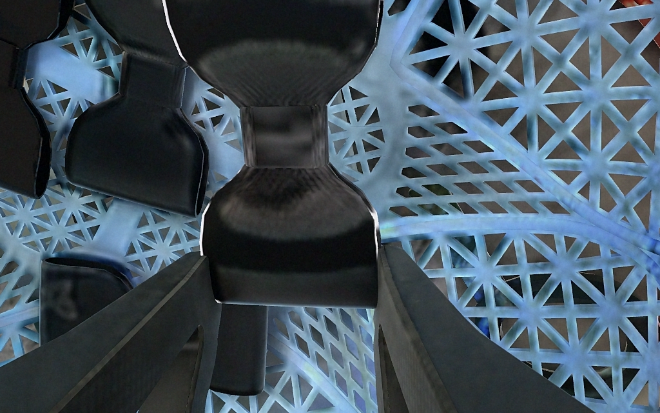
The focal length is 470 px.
Find which of the light blue lattice basket at column 395, row 91 and the black bow at column 282, row 48 lies farther from the camera. Return JSON.
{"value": "light blue lattice basket"}
Estimate how far from the lens point column 324, row 399 is. Measure in cm. Return JSON.
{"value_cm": 15.0}
Compared with point column 22, row 262, is point column 86, row 141 closer to the camera? Return JSON.
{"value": true}
how far is the black bow at column 282, row 48 from the light blue lattice basket at column 395, row 91 in real life
Measure in cm. Return JSON.
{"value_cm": 5.1}
depth from camera for point column 373, row 81
Measure in cm. Return JSON.
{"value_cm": 11.7}
Next, the distance between point column 73, row 84 and point column 86, row 141. Measure in cm. Return JSON.
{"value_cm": 1.7}
Determine whether point column 73, row 84 is located at a distance greater than 20 cm from the camera. Return JSON.
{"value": false}
Quick one: depth of point column 145, row 28? Measure in cm. Return JSON.
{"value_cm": 11.0}
